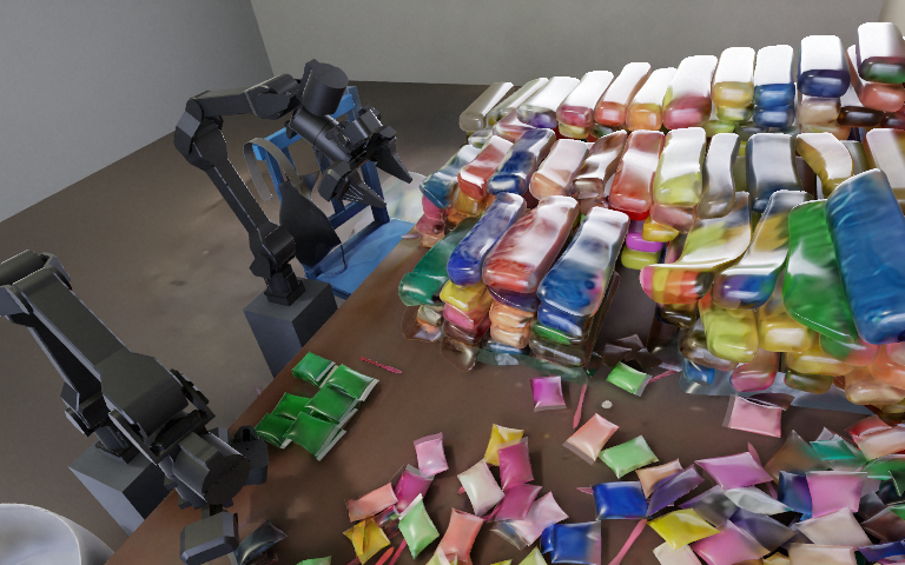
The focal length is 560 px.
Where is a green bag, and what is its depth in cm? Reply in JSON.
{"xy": [347, 374], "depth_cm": 96.7}
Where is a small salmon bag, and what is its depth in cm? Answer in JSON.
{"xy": [462, 530], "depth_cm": 73.5}
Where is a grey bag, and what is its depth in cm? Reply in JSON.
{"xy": [259, 540], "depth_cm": 75.8}
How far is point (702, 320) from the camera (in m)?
0.87
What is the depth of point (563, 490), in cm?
78.6
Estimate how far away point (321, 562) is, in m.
0.73
